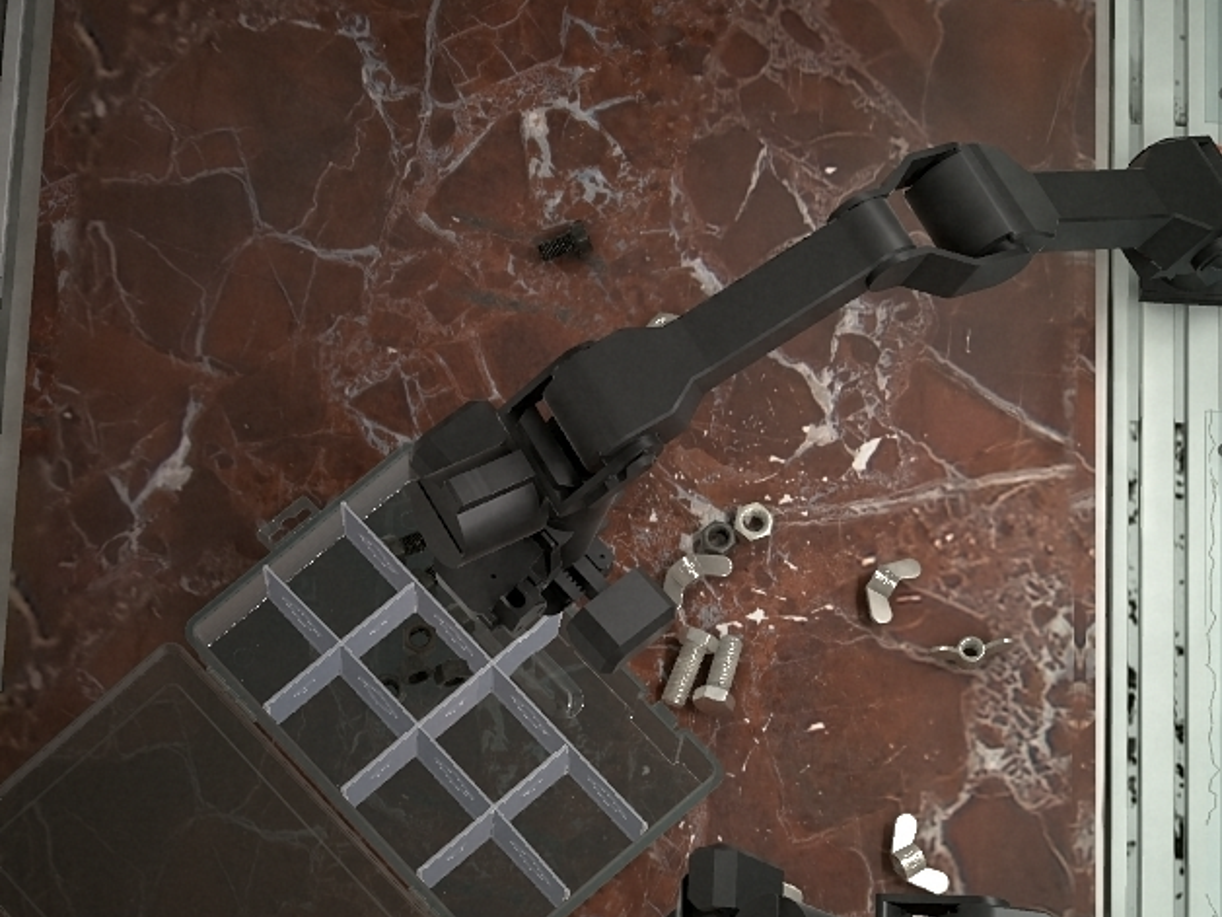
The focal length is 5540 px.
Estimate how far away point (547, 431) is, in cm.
326.7
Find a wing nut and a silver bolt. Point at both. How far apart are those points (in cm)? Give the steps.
Wing nut: pixel (884, 585), depth ≈ 353.7 cm
Silver bolt: pixel (724, 655), depth ≈ 351.6 cm
Difference in the image plane ≈ 11.1 cm
Depth difference = 353.7 - 351.6 = 2.1 cm
Straight-line distance = √(difference in the image plane² + depth difference²) = √(11.1² + 2.1²) = 11.3 cm
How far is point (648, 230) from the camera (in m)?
3.630
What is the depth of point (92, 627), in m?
3.514
